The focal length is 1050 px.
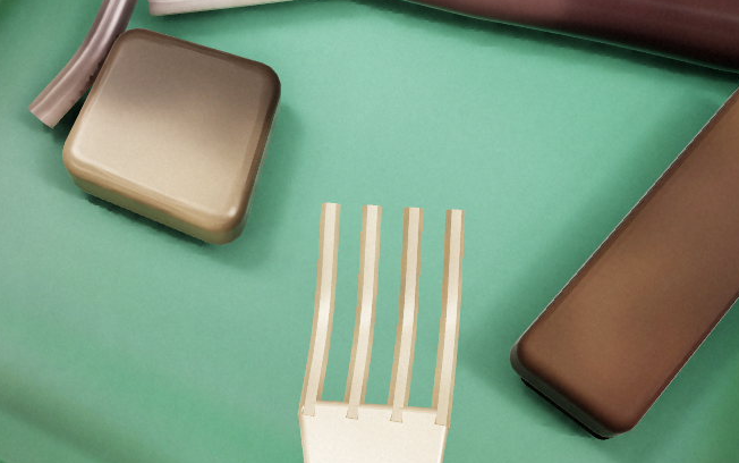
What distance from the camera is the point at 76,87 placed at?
309mm

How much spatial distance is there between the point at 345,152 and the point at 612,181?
0.279 feet

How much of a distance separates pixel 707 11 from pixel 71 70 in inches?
7.64

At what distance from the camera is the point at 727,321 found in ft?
1.055

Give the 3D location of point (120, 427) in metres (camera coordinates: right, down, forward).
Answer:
(-0.070, 0.055, 0.295)

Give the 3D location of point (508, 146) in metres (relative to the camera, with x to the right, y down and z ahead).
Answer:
(0.044, -0.027, 0.332)

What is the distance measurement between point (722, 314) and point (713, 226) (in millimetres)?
26

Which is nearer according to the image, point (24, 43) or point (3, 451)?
point (3, 451)

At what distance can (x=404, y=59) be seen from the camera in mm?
338

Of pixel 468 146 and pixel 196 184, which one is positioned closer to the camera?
pixel 196 184

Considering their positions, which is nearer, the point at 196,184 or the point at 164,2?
the point at 196,184

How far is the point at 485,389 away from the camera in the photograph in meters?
0.308

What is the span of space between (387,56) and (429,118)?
0.025 metres

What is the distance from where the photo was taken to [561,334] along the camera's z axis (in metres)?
0.288

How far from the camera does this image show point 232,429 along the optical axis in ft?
0.976

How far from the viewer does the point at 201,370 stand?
0.302m

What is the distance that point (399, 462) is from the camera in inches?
6.34
